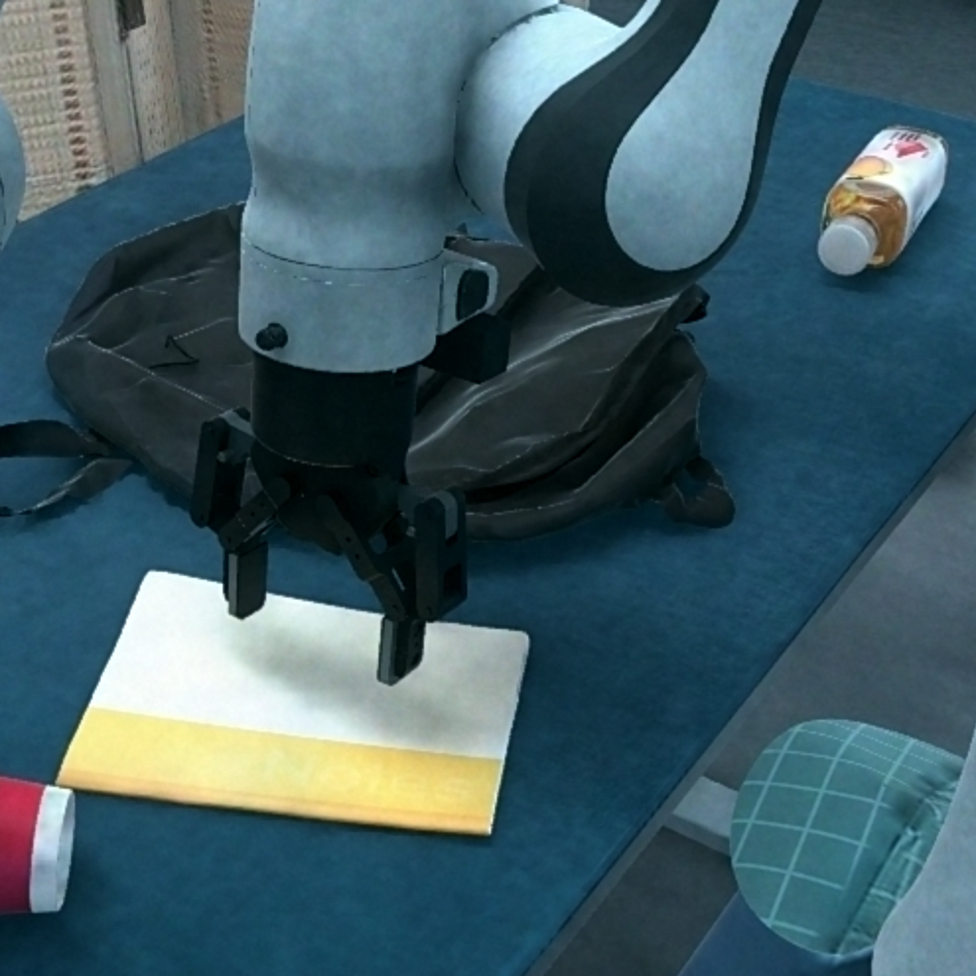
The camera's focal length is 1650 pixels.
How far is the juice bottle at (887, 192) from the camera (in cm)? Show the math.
Physical span ≈ 6.9 cm
Edges: (850, 167), (922, 215)
Span in pixels = √((922 - 850)² + (215 - 167)²) = 87 px
Distance from the camera = focal length × physical span / span in pixels = 1650 × 6.9 / 87 = 130.9 cm
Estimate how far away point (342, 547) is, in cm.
76.2
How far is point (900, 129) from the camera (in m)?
1.292
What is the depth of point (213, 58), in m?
1.861
